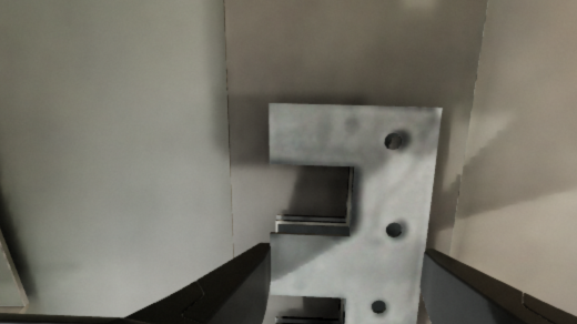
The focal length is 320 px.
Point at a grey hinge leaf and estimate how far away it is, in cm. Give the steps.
Location: (311, 139)
Edges: (270, 249), (423, 253)
Span in the image = √((423 - 270)² + (253 - 249)²) = 153 px
Actual span ≈ 4.8 cm
Distance = focal length · actual span / span in the image = 320 · 4.8 / 153 = 10.0 cm
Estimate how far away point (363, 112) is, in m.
0.09
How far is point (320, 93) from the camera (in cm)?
10.8
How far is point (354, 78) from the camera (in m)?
0.11
